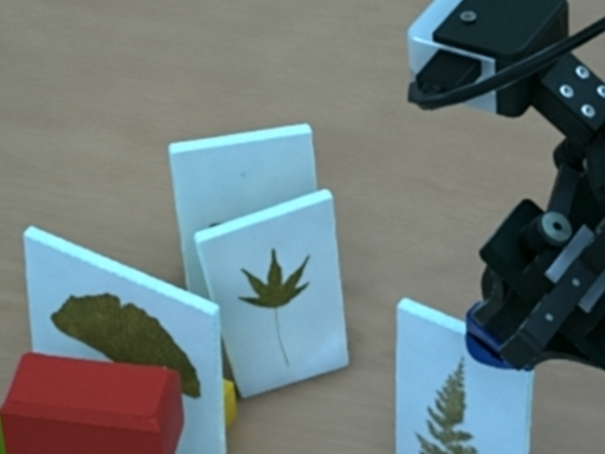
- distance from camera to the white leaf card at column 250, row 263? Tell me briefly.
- Roughly 117.7 cm from the viewpoint.
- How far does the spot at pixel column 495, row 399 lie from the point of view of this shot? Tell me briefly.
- About 109.3 cm.
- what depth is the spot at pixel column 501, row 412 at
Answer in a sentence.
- Its depth is about 109.6 cm.
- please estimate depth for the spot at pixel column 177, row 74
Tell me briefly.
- Depth: 137.8 cm.
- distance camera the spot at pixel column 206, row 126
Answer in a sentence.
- The depth is 134.9 cm.
